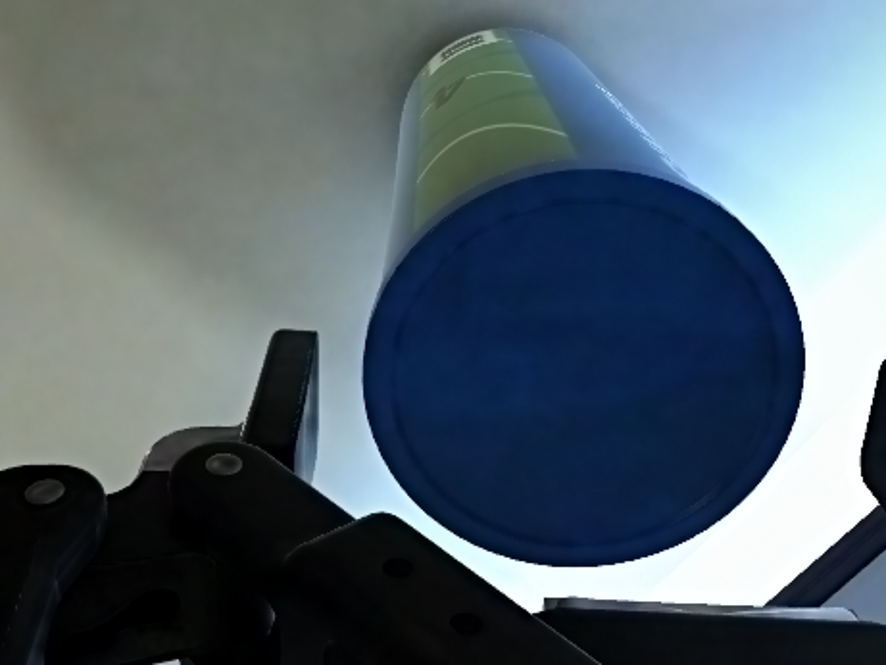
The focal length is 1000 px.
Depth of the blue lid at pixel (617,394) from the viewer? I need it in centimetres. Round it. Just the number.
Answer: 17
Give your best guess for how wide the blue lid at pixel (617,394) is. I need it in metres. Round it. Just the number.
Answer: 0.08
